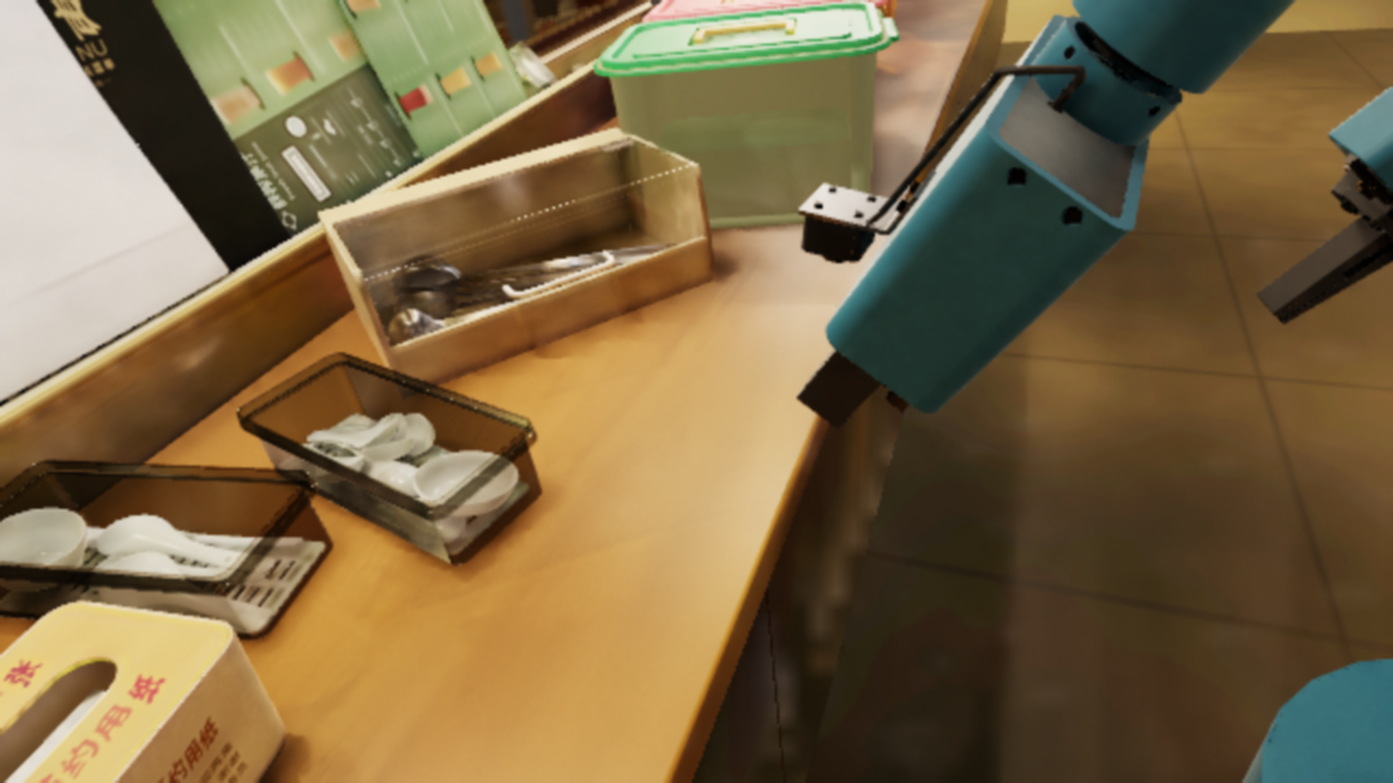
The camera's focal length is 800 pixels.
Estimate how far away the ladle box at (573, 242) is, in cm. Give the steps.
Physical span ≈ 37.3 cm
Opposite edges: (354, 305), (707, 205)
Apparent span = √((707 − 354)² + (305 − 205)²) = 367 px
Depth = focal length × physical span / apparent span = 800 × 37.3 / 367 = 81.3 cm
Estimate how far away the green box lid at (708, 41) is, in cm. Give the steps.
Physical span ≈ 34.9 cm
Opposite edges: (605, 51), (894, 24)
Apparent span = √((894 − 605)² + (51 − 24)²) = 290 px
Depth = focal length × physical span / apparent span = 800 × 34.9 / 290 = 96.3 cm
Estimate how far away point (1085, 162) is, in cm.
21.9
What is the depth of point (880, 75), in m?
1.55
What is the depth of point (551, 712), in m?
0.48
